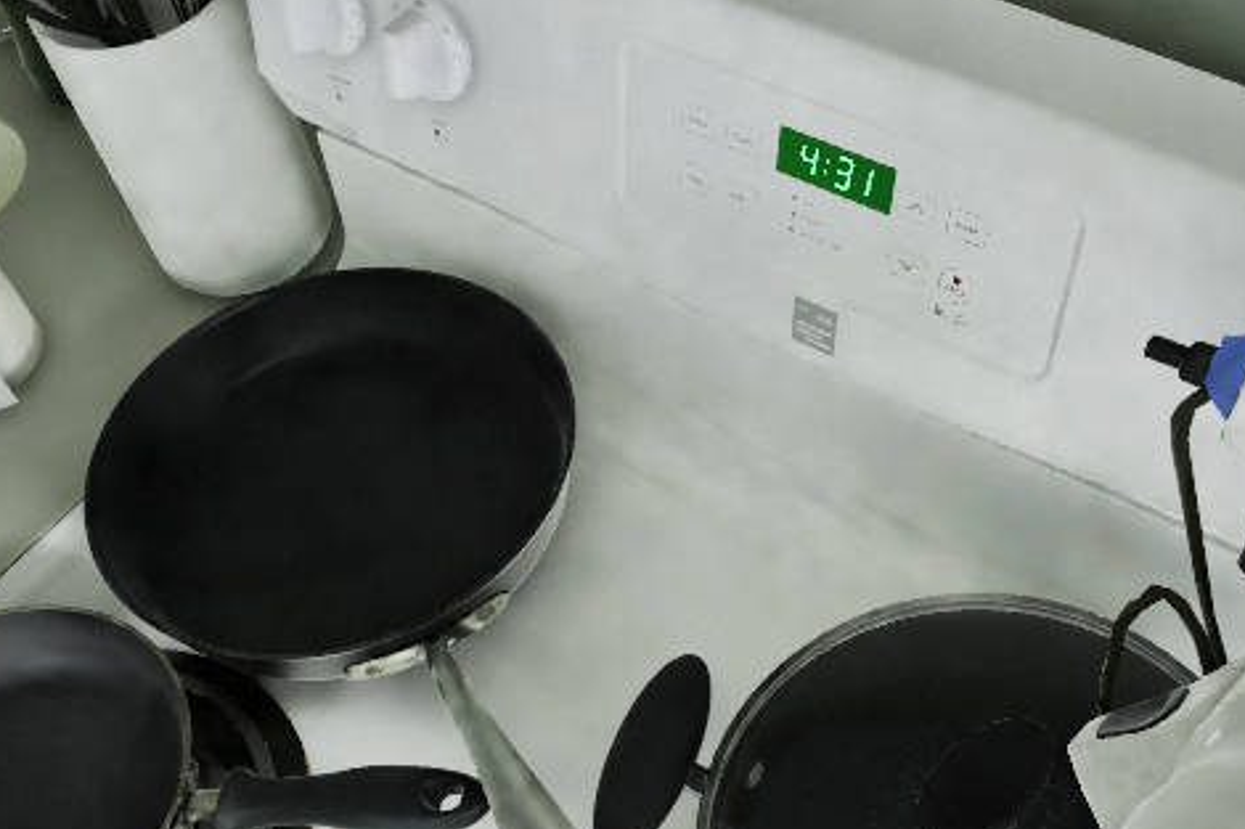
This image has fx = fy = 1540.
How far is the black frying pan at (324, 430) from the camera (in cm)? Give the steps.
Physical size ≈ 21.1 cm
Edges: (336, 678), (566, 368)
Size in the image = √((566 − 336)² + (678 − 368)²) = 386 px
Distance from the camera = focal length × physical size ÷ size in the image = 1540 × 21.1 ÷ 386 = 84.2 cm
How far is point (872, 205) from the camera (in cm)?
67.2
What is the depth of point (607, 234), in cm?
77.5
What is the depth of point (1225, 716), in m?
0.394
